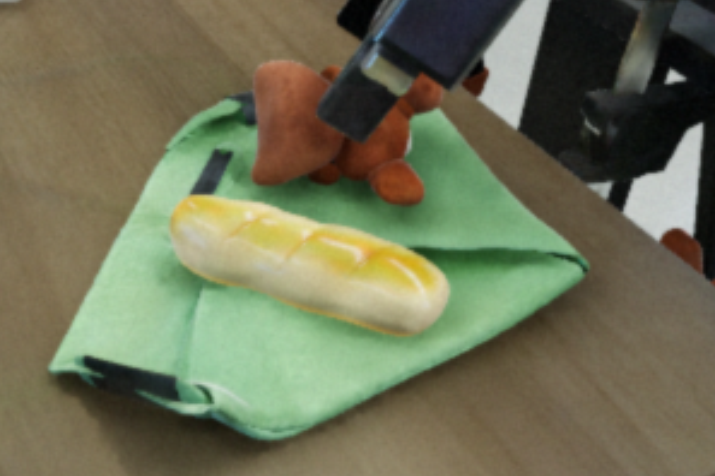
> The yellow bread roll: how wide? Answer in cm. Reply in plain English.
Around 3.0 cm, I'd say.
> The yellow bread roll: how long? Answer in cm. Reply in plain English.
9.8 cm end to end.
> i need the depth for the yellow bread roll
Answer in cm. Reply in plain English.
Close to 34.5 cm.
